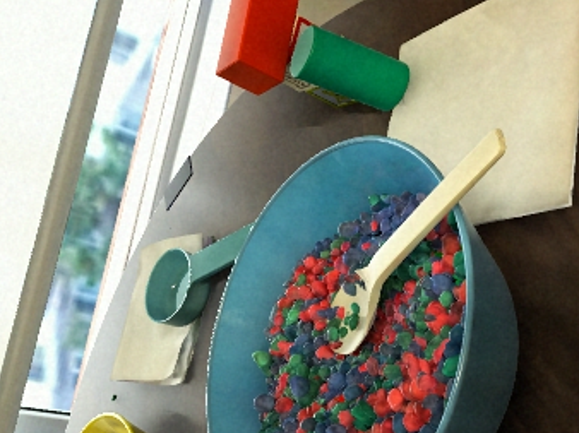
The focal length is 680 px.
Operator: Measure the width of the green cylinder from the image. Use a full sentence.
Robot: The width of the green cylinder is 3cm.
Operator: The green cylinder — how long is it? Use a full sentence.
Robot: The physical length of the green cylinder comes to roughly 7cm.
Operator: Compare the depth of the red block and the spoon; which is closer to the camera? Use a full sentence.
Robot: Between the red block and the spoon, the lens is nearest to the spoon.
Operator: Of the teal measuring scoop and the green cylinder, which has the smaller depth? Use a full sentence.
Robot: Checking the teal measuring scoop against the green cylinder, the one with less depth is the green cylinder.
